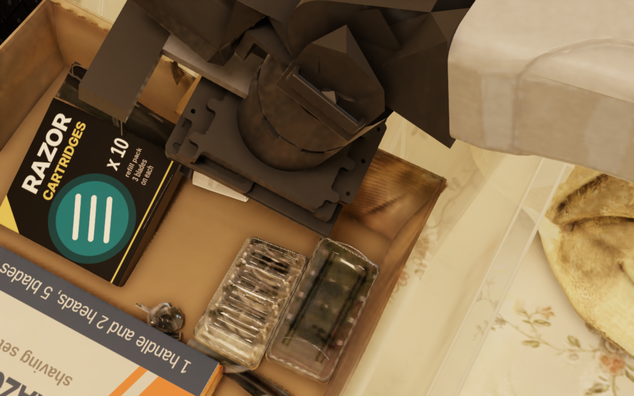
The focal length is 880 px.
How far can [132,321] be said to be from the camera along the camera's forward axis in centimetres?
53.8

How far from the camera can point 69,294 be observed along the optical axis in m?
0.541

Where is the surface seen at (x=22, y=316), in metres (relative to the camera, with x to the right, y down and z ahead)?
(-0.178, 0.072, 0.533)

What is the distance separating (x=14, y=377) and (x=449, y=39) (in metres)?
0.365

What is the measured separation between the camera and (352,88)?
0.306 m

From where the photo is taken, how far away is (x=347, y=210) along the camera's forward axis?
0.610 m

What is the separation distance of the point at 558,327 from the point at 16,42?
405mm

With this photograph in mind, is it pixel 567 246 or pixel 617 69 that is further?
pixel 567 246

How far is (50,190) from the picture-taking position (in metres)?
0.576

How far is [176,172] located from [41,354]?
141 millimetres

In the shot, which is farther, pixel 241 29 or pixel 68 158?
pixel 68 158

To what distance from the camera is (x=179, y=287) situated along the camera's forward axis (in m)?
0.580

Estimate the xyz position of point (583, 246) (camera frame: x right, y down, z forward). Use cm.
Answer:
(17.4, 3.2, 57.7)

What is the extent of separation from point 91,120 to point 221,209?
0.105 m

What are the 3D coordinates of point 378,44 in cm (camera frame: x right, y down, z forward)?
(2.0, -5.1, 29.4)

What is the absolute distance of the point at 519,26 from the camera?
0.267 metres

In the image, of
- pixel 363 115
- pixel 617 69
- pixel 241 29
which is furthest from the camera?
pixel 241 29

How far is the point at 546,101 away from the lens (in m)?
0.274

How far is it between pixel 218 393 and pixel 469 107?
32.7 cm

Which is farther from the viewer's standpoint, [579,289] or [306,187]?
[579,289]

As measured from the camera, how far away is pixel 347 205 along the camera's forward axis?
0.605m

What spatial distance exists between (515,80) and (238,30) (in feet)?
0.413

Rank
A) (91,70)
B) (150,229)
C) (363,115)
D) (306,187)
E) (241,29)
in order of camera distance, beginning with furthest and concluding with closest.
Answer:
(150,229) > (306,187) > (91,70) > (241,29) > (363,115)
